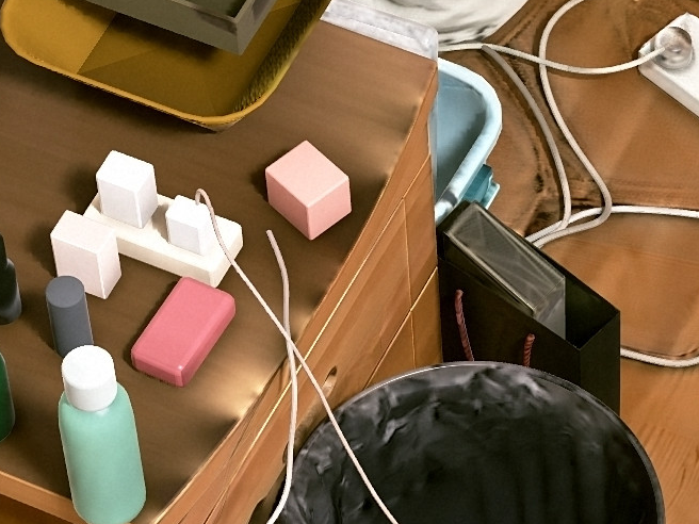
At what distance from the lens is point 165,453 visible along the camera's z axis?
9.989 ft

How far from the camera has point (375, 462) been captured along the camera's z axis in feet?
10.858

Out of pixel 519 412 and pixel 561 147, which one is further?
pixel 561 147

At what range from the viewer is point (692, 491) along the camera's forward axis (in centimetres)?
356.4

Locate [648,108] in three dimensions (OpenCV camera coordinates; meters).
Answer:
(0.261, -0.134, 3.803)

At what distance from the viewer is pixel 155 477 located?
3.033 meters

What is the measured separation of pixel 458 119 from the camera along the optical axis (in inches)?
143.61

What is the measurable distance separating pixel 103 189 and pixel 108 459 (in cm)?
24.8

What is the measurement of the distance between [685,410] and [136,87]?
62.9cm

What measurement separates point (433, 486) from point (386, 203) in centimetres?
27.8

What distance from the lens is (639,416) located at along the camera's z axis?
3.610 m

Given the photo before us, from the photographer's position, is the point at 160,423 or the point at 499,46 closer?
the point at 160,423

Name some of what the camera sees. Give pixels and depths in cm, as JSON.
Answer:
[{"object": "pink-red rectangular block", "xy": [178, 328], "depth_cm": 307.7}, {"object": "white box", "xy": [74, 247], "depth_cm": 308.8}, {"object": "mint green flask", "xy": [106, 404], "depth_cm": 290.7}, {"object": "grey cylinder", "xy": [71, 323], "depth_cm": 305.9}]

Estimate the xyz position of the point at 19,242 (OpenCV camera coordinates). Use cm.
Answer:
(-23.9, -1.4, 316.0)

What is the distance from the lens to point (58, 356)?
10.165 feet

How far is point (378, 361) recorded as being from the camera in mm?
3368

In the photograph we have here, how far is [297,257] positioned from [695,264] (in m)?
0.650

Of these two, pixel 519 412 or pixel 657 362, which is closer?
pixel 519 412
